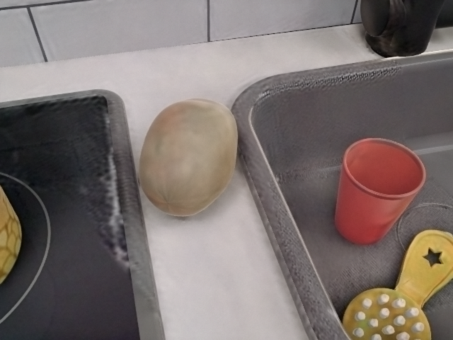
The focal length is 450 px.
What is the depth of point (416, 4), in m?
0.244
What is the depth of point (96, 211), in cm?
18.8
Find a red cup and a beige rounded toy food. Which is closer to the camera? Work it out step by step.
Red cup: at (370, 168), depth ≈ 26.3 cm
Beige rounded toy food: at (198, 134), depth ≈ 17.2 cm
Compare the depths: 17.2 < 26.3
Closer: beige rounded toy food
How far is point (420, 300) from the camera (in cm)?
22.7
